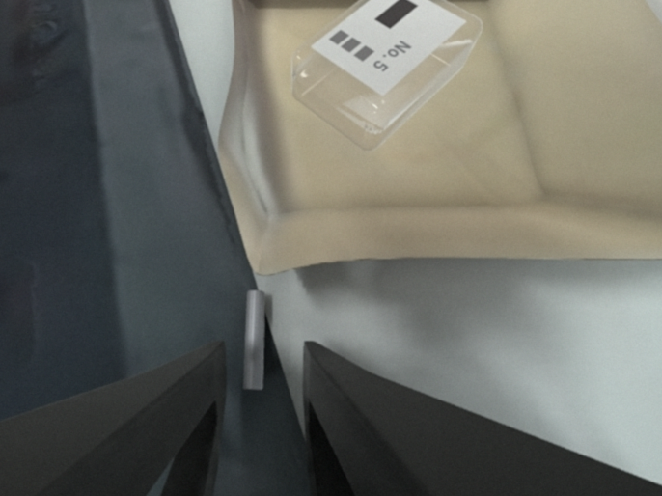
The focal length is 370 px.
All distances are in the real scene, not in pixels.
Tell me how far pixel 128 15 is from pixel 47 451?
0.177 meters

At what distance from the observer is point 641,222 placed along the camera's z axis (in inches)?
4.47

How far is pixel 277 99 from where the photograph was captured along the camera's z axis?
136 millimetres

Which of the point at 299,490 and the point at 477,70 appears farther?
the point at 477,70

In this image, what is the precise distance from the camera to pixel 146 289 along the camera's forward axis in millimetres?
107

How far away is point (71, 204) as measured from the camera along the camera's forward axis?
0.367 feet

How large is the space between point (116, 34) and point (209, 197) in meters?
0.088

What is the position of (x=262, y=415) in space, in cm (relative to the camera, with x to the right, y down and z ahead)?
(-2.1, 4.6, 10.2)

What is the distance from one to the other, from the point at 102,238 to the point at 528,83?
162 millimetres

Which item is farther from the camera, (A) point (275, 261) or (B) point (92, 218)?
(B) point (92, 218)

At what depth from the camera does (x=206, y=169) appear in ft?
0.407

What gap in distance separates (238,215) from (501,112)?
11.5 cm

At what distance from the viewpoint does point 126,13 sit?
143 mm

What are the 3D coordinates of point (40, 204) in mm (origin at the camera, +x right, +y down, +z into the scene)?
(-100, -15, 110)

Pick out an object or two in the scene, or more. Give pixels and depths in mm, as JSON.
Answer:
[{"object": "clear plastic box", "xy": [381, 53], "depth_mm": 120}, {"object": "small gray bar", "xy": [257, 366], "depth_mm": 98}]

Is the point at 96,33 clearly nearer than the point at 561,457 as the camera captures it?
No

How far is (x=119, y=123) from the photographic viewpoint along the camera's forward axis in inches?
4.91

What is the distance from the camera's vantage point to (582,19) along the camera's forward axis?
0.137 metres
